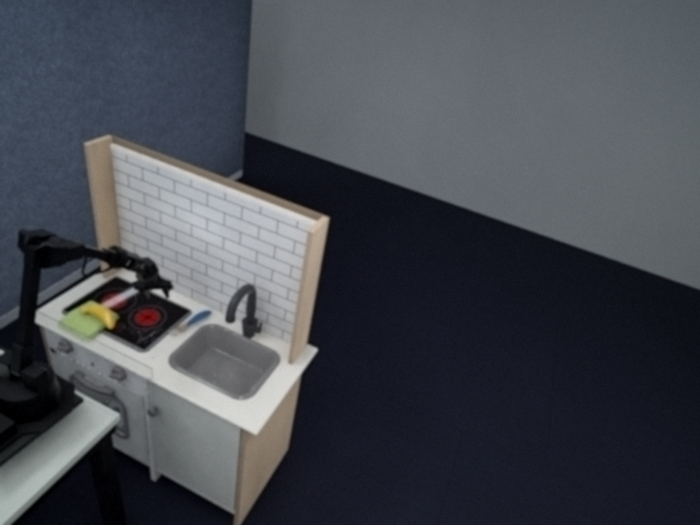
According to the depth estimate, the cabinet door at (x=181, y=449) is 1.32 m from the camera.
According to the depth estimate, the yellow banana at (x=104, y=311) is 1.29 m from the camera.
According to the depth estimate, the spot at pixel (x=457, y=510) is 1.61 m from the camera.
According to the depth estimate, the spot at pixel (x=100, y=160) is 1.27 m from the camera.
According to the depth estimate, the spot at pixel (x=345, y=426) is 1.81 m from the camera.
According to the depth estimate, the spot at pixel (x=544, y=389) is 2.15 m from the camera.
